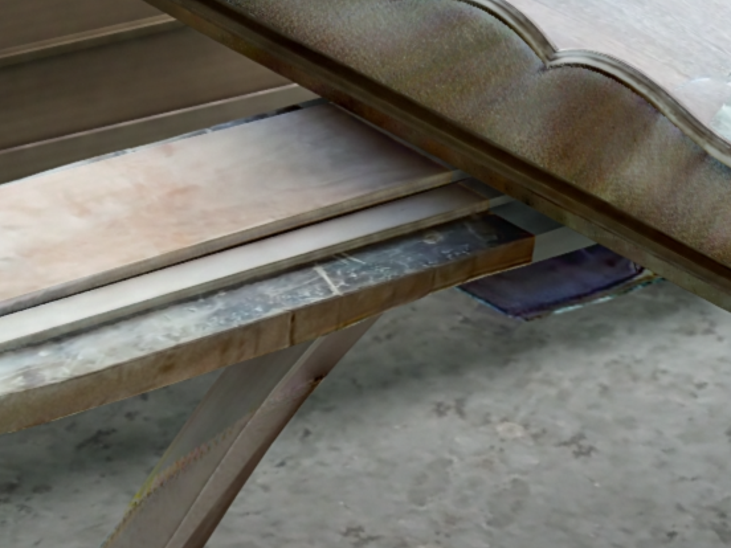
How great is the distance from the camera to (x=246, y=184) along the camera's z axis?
310.2 centimetres

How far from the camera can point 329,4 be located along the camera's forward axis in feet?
10.478

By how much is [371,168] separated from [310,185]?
63 mm

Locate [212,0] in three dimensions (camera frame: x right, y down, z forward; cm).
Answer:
(-14.8, -26.5, 330.1)

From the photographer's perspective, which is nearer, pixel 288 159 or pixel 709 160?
pixel 709 160

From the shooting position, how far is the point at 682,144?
2946 millimetres

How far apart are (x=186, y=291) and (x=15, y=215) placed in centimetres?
18.1

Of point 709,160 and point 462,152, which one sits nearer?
point 709,160

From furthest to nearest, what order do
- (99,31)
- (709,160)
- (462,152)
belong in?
1. (99,31)
2. (462,152)
3. (709,160)

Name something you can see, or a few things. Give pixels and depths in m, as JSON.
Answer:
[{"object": "wooden board", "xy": [85, 237], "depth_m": 3.030}]

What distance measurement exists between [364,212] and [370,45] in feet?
0.586

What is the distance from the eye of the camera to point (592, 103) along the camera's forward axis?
9.852 feet

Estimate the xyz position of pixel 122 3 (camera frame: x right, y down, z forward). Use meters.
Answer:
(-0.272, -0.304, 3.822)

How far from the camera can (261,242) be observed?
3.051 meters

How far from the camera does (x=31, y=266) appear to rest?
299.3 centimetres

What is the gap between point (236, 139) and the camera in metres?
3.159

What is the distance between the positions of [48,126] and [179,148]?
0.706 meters

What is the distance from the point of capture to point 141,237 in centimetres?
303.3
